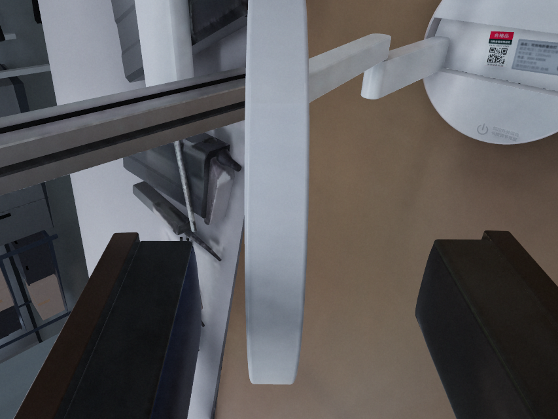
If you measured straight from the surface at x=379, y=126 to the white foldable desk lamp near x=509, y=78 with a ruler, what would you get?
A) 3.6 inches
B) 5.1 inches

B)

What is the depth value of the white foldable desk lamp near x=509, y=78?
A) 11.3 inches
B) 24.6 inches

A)

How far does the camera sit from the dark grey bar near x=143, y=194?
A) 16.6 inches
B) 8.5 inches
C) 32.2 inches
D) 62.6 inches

C)

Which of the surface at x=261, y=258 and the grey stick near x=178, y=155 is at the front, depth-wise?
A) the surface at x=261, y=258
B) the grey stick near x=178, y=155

A)

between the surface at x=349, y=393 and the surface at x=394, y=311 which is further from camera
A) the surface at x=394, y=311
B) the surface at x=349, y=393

B)

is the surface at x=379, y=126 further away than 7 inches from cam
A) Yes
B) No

A)

